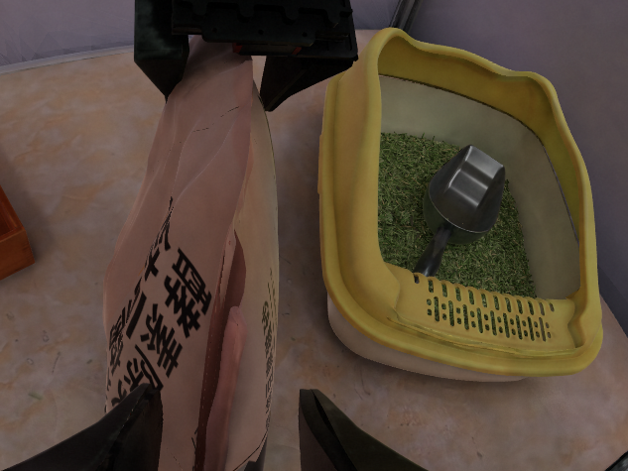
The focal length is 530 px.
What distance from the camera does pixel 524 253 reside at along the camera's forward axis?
22.94 inches

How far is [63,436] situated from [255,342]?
28.7 centimetres

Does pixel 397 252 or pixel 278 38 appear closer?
pixel 278 38

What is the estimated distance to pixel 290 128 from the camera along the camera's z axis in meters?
0.63

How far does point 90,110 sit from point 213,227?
0.50m

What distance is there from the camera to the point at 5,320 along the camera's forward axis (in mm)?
398

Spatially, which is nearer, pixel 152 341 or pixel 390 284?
pixel 152 341

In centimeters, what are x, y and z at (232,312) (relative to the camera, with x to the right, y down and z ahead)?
(-1.6, 1.5, 10.4)

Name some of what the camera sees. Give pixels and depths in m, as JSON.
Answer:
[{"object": "grey metal scoop", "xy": [474, 196], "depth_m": 0.595}]

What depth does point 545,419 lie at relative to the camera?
0.47 meters

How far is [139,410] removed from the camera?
116mm

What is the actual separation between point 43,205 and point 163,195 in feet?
1.05

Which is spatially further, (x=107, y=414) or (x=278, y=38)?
(x=278, y=38)

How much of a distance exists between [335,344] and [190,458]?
29.4 centimetres

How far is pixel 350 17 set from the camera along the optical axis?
25.0cm

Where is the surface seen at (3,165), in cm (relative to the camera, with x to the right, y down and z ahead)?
(-32.7, -7.9, 49.7)

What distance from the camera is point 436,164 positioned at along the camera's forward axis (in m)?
0.63

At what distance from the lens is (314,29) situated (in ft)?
0.75
